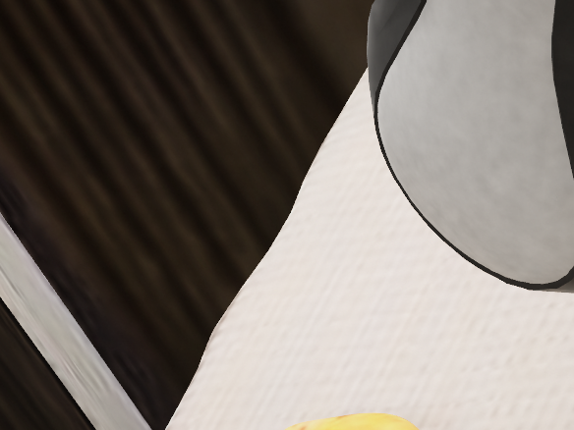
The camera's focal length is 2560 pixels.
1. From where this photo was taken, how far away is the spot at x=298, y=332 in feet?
Approximately 4.3 feet.
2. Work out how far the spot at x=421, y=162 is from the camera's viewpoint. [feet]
Approximately 2.0 feet.
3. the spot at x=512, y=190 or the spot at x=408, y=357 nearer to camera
The spot at x=512, y=190.
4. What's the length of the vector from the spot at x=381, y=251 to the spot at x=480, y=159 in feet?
Approximately 2.4 feet.
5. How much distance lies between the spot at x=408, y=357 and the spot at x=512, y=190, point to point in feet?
Approximately 2.1 feet.
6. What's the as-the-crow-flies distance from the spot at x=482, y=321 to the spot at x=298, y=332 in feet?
Approximately 0.4 feet.
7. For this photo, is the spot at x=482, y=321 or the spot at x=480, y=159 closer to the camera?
The spot at x=480, y=159.
